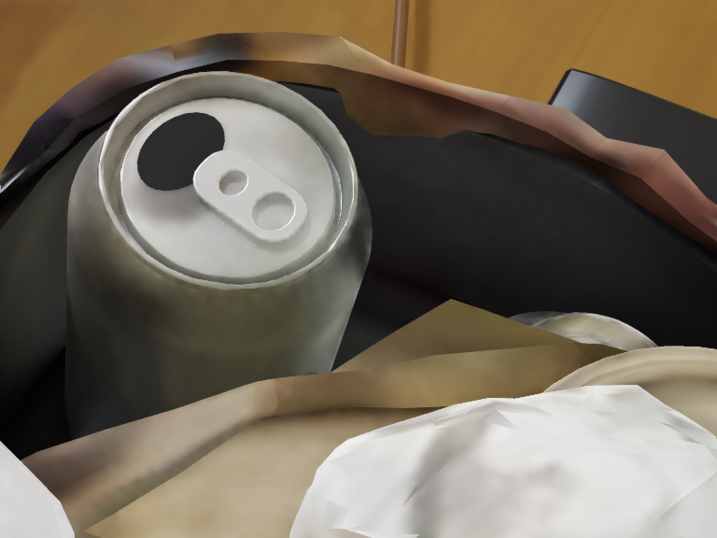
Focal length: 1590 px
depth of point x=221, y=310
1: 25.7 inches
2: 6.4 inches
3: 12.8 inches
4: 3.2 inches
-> 3
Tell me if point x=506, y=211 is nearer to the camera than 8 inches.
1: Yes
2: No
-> 2
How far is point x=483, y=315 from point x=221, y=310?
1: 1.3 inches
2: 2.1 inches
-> 2
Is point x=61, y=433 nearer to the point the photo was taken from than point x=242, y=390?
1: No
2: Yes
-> 1
